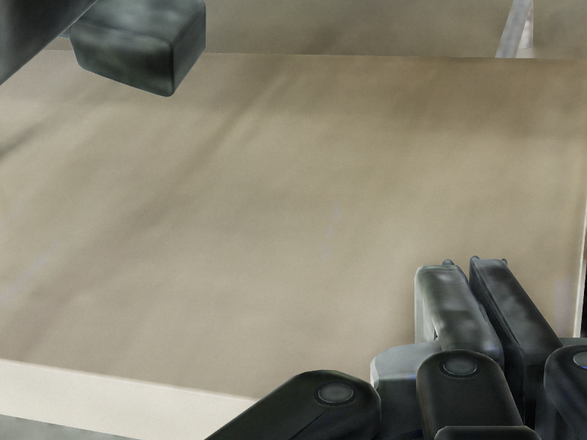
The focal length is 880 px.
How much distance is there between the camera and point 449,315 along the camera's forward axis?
0.145 meters

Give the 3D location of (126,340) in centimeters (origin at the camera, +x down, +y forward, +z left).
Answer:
(2.6, 19.2, 3.6)

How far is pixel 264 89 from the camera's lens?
0.282 meters

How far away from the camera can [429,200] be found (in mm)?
220

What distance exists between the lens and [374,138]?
0.248m

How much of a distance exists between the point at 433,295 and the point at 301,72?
0.492ft

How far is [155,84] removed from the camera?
129mm

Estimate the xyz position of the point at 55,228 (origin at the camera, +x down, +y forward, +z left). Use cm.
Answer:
(0.2, 23.2, 6.3)

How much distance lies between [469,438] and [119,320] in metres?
0.115

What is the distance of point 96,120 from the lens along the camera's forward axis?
0.280 m

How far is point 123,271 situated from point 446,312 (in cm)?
9.4

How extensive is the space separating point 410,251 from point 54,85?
0.159 metres

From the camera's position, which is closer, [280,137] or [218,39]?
[280,137]

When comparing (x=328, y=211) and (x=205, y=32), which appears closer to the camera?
(x=205, y=32)

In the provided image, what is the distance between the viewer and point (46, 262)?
0.721 ft

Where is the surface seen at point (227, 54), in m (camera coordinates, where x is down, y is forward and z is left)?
(-0.058, 0.308, 0.023)

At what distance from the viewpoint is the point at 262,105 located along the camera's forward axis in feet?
0.897

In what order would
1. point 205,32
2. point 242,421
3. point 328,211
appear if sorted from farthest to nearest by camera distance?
point 328,211, point 205,32, point 242,421

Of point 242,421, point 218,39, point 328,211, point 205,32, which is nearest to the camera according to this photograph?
point 242,421

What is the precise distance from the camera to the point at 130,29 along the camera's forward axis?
12.5 cm

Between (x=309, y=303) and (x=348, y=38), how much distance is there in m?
0.285

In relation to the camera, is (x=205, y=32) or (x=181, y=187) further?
(x=181, y=187)

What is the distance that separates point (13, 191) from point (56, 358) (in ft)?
0.252
